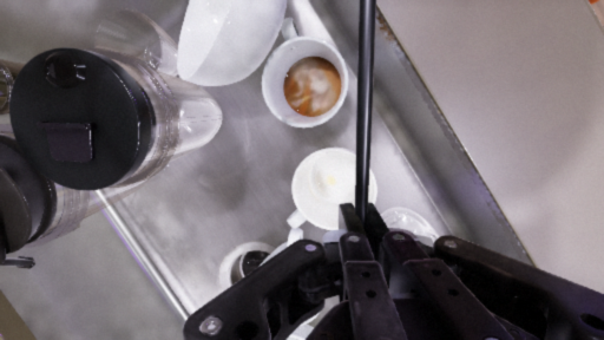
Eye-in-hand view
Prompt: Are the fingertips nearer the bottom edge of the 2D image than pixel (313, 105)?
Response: yes

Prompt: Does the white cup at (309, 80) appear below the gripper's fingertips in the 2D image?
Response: no

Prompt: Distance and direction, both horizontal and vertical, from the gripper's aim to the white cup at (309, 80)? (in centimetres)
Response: left by 1.7 cm, up by 7.3 cm

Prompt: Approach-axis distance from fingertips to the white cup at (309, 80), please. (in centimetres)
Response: 21.8 cm

